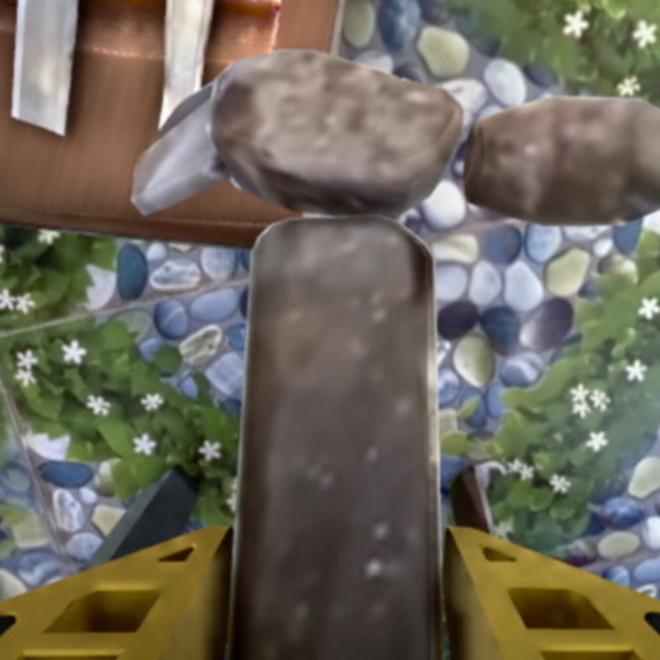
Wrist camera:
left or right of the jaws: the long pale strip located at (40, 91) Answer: Left.
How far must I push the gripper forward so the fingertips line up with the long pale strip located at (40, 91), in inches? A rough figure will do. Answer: 6 inches.
